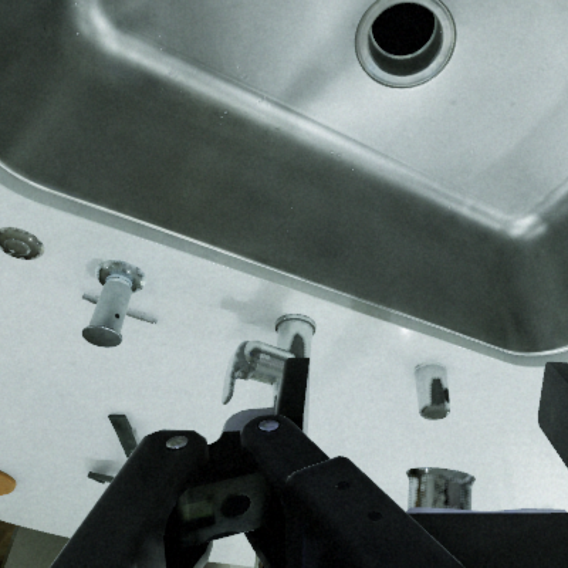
Prompt: Going 0.19 metres along the direction the fingers point: short of the spot at pixel x=246, y=281 still? True or false?
Response: true

Prompt: Is the spot at pixel x=226, y=385 located on the left relative to the gripper in this image? True or false?
Response: true

Prompt: Does the spot at pixel x=246, y=281 lie on the left-hand or right-hand side of the gripper?
Response: left

Prompt: Along the approach direction, how far must the gripper still advance to reach the spot at pixel x=226, y=385 in metres?
Response: 0.360 metres

Prompt: Which direction along the image's vertical axis must the gripper shift to point at the spot at pixel x=226, y=385?
Response: down

